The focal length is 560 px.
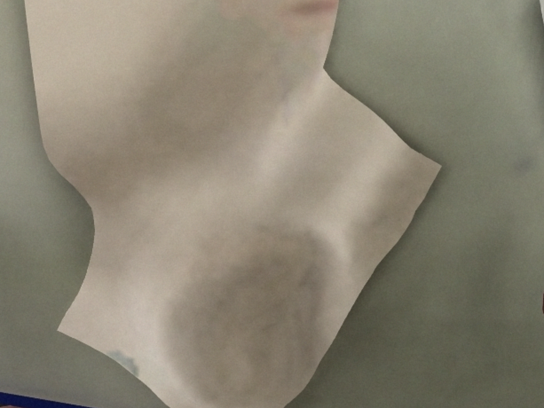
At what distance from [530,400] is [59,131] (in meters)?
0.112

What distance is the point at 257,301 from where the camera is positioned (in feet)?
0.350

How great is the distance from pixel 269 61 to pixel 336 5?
1.3cm

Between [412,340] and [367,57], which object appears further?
[412,340]

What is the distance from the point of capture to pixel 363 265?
0.339 ft

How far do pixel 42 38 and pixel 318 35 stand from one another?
4.3 cm

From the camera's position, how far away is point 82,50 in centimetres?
8.5

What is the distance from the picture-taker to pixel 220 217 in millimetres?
102

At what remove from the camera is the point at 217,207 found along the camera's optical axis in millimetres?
102

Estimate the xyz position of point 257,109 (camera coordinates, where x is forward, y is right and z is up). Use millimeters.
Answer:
(97, -3, 16)

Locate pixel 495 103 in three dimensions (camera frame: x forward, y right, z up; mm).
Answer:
(101, 37, 17)

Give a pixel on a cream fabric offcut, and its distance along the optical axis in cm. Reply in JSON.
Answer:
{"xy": [240, 138], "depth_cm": 9.9}

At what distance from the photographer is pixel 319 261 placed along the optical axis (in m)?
0.106

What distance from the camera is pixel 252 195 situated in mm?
101

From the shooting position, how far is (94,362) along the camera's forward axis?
11.6 centimetres

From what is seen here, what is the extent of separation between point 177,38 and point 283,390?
0.075 m
